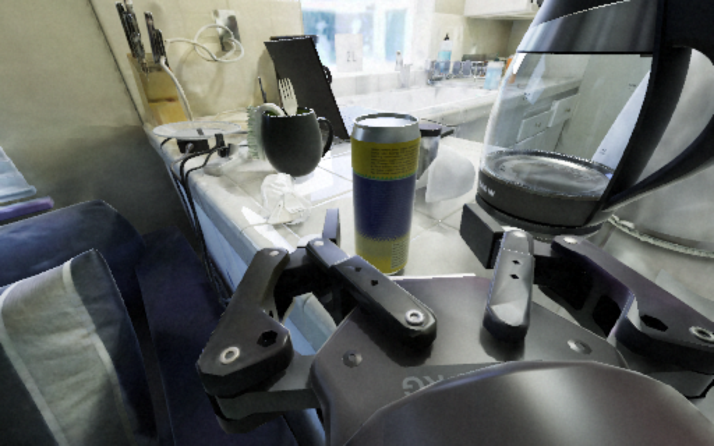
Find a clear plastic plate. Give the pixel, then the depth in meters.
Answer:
(225, 127), 0.710 meters

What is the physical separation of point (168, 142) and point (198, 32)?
1.421ft

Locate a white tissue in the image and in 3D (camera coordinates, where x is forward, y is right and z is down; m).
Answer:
[445, 181], at (0.339, 0.111, -0.052)

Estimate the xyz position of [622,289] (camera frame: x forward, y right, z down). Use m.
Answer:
(0.088, 0.087, 0.022)

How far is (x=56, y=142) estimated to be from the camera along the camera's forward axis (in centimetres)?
79.4

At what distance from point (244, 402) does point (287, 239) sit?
26.8 cm

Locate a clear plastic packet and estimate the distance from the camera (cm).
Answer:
[285,194], 40.3 cm

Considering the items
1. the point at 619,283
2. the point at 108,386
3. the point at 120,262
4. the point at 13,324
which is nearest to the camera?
the point at 619,283

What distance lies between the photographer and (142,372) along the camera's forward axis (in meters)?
0.539

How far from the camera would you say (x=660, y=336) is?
71 mm

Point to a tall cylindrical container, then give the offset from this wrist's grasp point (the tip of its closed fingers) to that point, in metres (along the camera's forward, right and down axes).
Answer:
(388, 172), offset (0.037, -0.002, -0.034)

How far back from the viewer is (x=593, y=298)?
3.93 inches

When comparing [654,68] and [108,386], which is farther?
[108,386]

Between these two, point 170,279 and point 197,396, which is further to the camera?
point 170,279

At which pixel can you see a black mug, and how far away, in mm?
(301,134), 439 mm

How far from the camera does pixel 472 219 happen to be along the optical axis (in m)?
0.149

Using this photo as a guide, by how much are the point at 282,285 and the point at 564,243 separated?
4.66 inches

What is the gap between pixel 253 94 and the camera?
1.076 m

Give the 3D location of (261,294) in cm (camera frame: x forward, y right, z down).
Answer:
(8.9, -3.2, 2.4)

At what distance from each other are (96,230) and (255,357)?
3.028ft

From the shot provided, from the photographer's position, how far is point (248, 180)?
0.487m

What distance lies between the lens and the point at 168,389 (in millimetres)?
499
